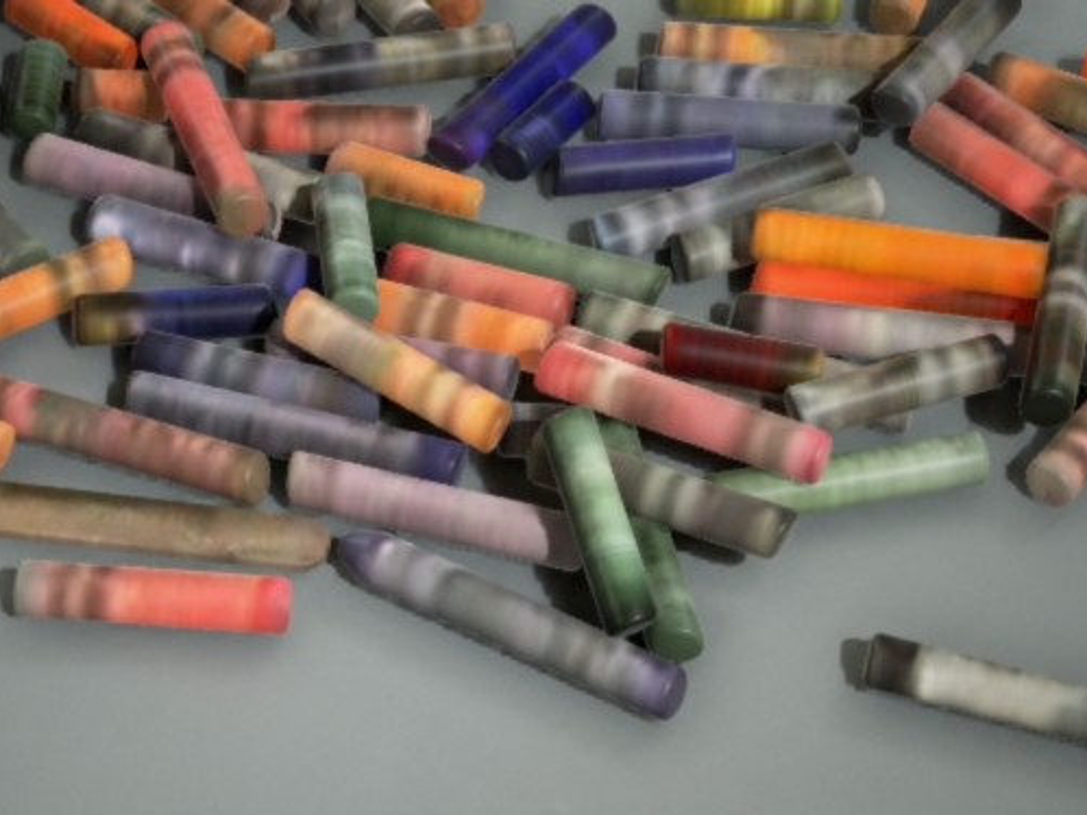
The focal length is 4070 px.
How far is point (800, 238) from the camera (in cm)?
62.2
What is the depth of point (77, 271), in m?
0.623
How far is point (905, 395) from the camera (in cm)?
60.2
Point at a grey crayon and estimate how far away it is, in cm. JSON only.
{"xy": [833, 402], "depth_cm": 59.9}
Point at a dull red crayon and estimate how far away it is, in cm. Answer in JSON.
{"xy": [144, 439], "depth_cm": 60.0}
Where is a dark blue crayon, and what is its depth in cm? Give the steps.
Pixel: (168, 312)
Edges: (72, 320), (278, 309)
Apparent size = sqrt((278 - 72)**2 + (320 - 309)**2) = 206 px
Actual size ~ 3.1 cm
Distance from the camera = focal length * actual size / apparent size = 4070 * 3.1 / 206 = 61.2 cm
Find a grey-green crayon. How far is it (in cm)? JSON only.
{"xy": [336, 188], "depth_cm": 62.5}
